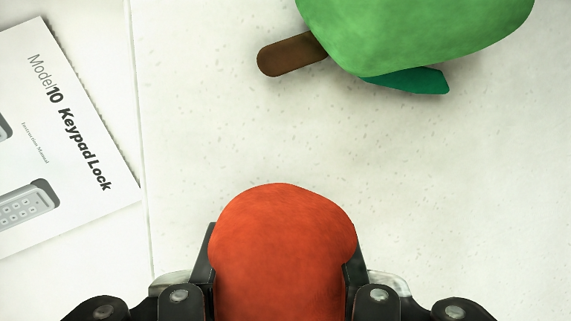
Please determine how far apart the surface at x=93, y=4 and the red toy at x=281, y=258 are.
26.3 cm
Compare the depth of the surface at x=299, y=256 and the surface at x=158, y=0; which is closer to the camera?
The surface at x=299, y=256
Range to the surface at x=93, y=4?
30.8 cm
